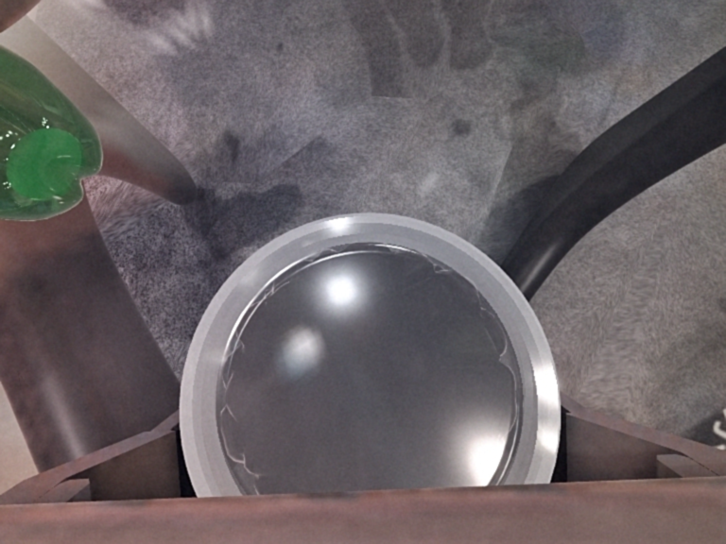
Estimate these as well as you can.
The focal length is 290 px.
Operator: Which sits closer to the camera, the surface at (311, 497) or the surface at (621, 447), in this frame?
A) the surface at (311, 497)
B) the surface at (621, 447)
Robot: A
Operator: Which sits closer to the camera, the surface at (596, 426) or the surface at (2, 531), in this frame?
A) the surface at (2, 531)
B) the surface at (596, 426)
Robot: A
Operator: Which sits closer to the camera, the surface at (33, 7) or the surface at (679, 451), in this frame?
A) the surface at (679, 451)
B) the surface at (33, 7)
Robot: A
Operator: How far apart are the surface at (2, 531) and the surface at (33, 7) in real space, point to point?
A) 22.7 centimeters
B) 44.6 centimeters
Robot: A
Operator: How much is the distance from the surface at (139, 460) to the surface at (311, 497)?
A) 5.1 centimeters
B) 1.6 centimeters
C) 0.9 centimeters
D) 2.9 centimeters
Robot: A
